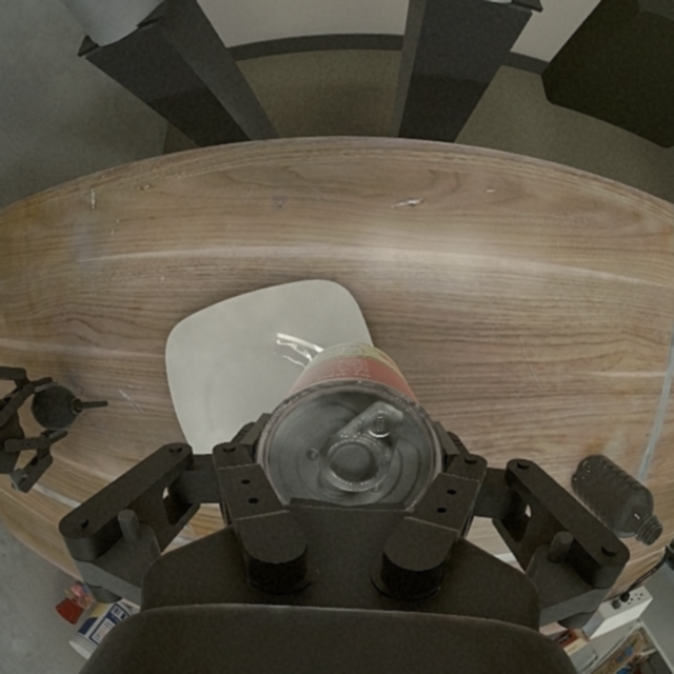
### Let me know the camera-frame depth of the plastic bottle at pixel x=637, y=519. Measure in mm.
181

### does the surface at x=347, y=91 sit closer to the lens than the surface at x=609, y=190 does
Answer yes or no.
no

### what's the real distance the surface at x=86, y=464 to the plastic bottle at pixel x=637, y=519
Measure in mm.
654

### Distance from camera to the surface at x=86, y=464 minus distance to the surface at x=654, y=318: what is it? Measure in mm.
86

